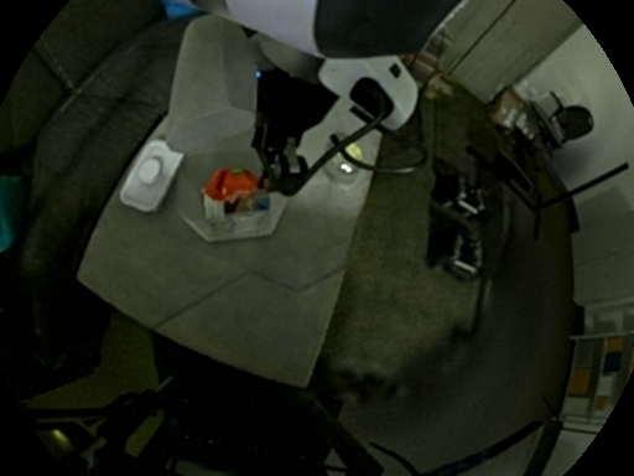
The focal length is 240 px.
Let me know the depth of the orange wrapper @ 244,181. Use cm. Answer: 36.0cm.
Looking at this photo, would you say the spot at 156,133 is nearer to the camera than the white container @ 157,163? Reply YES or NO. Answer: NO.
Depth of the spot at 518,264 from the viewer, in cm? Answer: 130.7cm.
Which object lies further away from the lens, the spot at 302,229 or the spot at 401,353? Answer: The spot at 401,353.
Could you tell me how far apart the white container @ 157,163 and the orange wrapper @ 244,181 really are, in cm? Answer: 21.6cm.
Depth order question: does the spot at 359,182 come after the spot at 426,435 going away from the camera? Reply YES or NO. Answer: NO.
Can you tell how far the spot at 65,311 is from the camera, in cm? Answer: 33.6cm.
